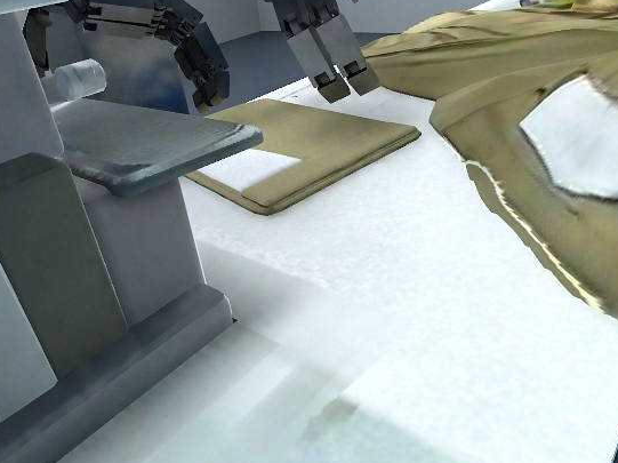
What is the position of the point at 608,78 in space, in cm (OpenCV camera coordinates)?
(22.7, -11.6, 40.0)

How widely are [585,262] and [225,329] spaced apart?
0.704 ft

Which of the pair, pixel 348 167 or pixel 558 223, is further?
pixel 348 167

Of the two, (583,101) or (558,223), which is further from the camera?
(583,101)

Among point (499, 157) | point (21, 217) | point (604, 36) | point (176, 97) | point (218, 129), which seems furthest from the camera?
point (176, 97)

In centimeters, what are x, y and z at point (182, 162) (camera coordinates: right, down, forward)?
(-6.6, -3.6, 27.1)

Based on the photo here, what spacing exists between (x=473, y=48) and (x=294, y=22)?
0.958ft

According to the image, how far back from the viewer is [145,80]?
0.753 meters

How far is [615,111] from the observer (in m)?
0.348

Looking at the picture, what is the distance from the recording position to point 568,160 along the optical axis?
14.05 inches

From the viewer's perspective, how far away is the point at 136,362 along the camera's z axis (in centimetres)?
26.8

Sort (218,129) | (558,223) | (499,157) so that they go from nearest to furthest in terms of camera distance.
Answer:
(218,129)
(558,223)
(499,157)

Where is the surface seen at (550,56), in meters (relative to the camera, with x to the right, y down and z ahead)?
(0.273, -0.198, 0.595)

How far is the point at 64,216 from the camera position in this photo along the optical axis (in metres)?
0.242

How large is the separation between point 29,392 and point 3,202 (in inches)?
3.63

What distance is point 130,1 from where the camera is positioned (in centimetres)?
46.3

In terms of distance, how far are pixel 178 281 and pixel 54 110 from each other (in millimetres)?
187

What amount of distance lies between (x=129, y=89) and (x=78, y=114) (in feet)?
1.295

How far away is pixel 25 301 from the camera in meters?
0.237

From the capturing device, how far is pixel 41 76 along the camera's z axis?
1.809 feet

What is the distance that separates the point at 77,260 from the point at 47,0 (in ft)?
0.389

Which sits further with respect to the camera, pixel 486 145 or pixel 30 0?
pixel 486 145

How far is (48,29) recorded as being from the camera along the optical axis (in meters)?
0.719
